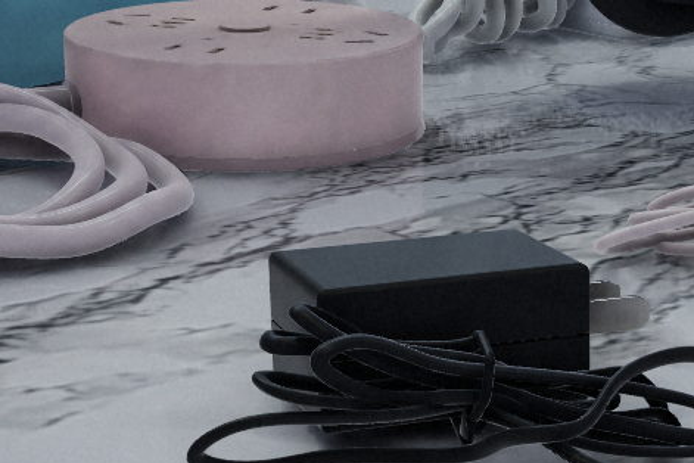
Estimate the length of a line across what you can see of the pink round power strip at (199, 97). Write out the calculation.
Real span ≈ 12.0 cm
Edges: (15, 159), (419, 25)
Span in the image = sqrt((419 - 15)^2 + (159 - 25)^2) = 426 px
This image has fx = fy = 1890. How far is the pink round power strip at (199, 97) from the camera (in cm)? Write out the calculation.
Depth = focal length * real span / span in the image = 1890 * 12.0 / 426 = 53.2 cm
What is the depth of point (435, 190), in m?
0.483
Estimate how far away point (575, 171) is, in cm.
50.4
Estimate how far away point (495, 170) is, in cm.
50.4
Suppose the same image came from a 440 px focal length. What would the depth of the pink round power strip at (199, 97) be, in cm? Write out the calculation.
Depth = focal length * real span / span in the image = 440 * 12.0 / 426 = 12.4 cm
